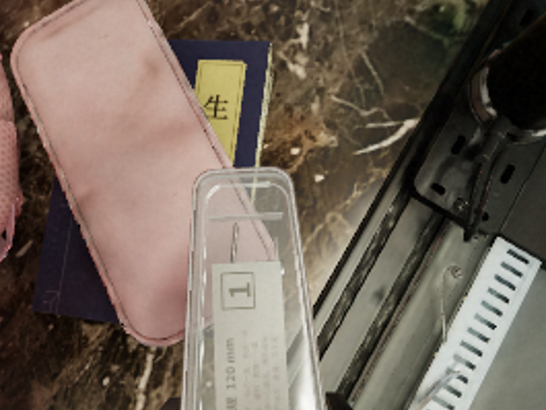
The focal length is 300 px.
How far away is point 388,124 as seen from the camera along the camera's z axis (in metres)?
0.24

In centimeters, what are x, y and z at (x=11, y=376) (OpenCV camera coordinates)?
(-17.7, 11.8, 18.4)

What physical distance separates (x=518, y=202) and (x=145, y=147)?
10.12 inches

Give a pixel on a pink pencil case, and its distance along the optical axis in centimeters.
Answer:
(108, 155), 17.0 centimeters

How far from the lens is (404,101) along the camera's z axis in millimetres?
250

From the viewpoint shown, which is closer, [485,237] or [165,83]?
[165,83]

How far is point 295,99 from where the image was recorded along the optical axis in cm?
24.3

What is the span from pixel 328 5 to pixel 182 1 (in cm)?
11.1

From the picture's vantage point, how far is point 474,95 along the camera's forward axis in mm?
230

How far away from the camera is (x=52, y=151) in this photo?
175 millimetres

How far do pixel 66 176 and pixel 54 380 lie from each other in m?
0.14

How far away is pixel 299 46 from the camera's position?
253 millimetres

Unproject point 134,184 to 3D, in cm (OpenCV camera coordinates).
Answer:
(-7.5, -0.7, 16.4)

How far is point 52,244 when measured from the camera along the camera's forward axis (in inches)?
7.44

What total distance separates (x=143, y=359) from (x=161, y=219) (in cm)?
10.9

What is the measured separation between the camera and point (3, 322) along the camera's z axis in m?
0.19

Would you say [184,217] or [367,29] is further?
[367,29]

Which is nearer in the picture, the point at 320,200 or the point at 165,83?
the point at 165,83
